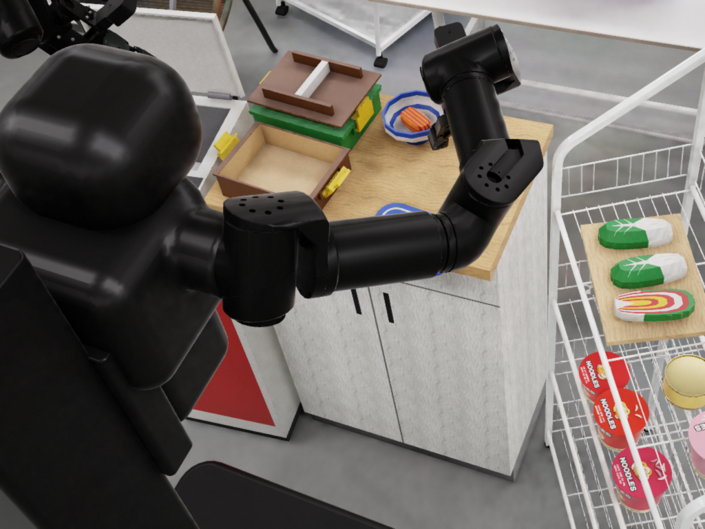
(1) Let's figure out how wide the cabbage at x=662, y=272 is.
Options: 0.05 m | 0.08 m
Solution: 0.05 m
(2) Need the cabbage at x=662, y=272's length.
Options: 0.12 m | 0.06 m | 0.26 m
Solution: 0.12 m
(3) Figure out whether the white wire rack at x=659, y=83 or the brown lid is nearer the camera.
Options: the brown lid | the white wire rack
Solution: the white wire rack
